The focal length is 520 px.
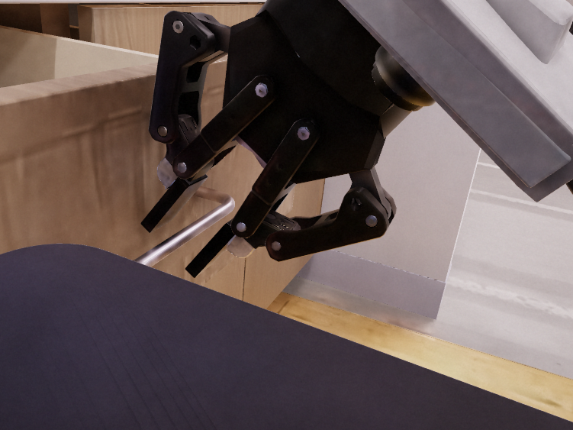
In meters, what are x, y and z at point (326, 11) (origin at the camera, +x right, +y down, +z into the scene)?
(0.014, -0.070, 0.179)

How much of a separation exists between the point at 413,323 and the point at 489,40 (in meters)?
1.44

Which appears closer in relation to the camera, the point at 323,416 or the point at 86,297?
the point at 323,416

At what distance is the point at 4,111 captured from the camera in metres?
0.19

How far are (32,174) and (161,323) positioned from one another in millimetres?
112

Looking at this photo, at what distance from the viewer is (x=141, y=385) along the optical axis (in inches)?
4.32

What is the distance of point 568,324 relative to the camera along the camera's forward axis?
1528 millimetres

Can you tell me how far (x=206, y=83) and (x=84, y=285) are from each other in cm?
18.9

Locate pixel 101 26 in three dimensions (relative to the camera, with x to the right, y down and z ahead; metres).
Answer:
(-0.188, -0.192, 0.534)

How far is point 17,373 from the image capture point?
110 mm

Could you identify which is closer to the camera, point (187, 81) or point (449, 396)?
point (449, 396)

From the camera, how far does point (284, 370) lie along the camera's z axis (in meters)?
0.12

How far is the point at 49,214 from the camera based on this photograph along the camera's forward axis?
8.63 inches

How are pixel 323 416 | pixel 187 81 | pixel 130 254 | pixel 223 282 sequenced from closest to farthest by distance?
pixel 323 416 → pixel 187 81 → pixel 130 254 → pixel 223 282

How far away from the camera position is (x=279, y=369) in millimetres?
118

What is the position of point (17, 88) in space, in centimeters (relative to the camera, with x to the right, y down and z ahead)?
(-10.5, -5.0, 20.6)

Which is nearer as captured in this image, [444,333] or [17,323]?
[17,323]

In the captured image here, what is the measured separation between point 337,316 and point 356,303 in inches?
3.75

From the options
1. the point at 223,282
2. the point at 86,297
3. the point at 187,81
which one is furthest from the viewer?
the point at 223,282

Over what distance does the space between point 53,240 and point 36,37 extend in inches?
14.07

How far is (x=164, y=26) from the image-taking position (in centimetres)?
22.6

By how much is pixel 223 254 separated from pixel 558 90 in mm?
300

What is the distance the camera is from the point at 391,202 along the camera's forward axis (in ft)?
0.77
